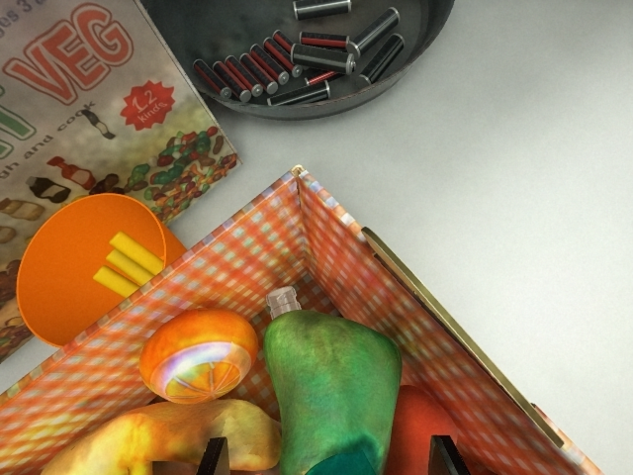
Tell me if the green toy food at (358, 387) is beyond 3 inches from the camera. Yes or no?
Yes
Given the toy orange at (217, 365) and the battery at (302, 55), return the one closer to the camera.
toy orange
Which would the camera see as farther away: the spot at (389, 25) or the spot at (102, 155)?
spot at (389, 25)
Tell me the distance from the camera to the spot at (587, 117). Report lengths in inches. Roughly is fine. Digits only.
10
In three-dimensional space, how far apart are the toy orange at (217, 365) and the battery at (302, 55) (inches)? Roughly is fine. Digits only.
9
